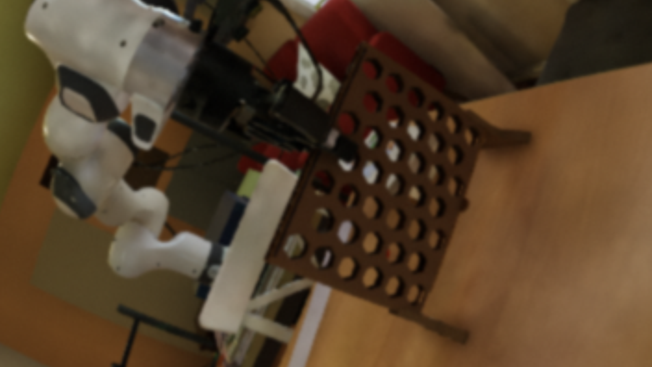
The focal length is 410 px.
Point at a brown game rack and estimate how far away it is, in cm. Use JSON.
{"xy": [304, 189], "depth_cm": 40.6}
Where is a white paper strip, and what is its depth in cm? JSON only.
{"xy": [313, 310], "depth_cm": 79.8}
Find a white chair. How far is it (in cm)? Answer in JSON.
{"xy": [623, 30], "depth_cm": 72.2}
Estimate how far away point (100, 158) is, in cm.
67.2
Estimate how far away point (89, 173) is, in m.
0.654
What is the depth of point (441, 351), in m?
0.468
